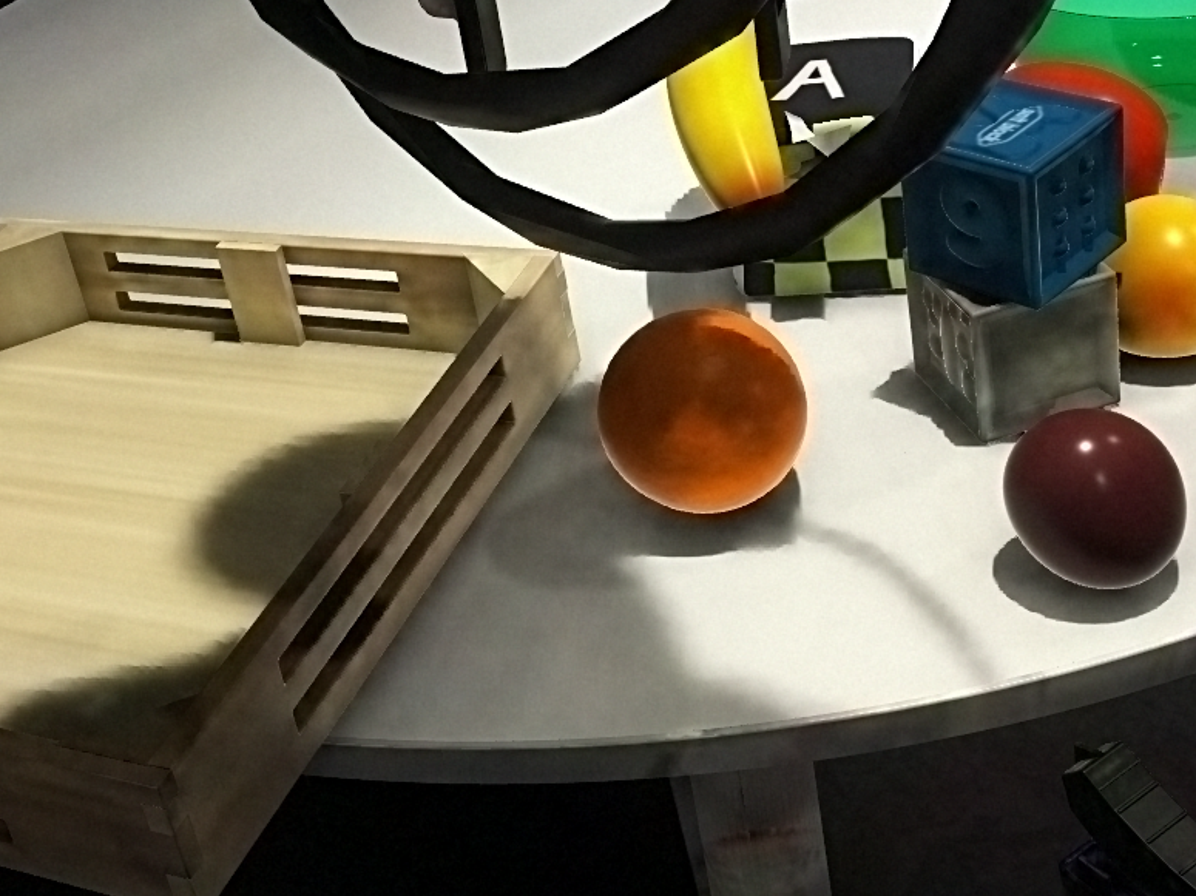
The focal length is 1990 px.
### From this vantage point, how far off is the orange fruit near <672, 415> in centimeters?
The depth is 66.1cm.

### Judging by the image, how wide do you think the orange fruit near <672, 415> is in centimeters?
It's about 7.1cm across.

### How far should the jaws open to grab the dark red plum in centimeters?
Somewhere near 5.3cm.

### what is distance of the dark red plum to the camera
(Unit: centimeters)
Maybe 59.8cm.

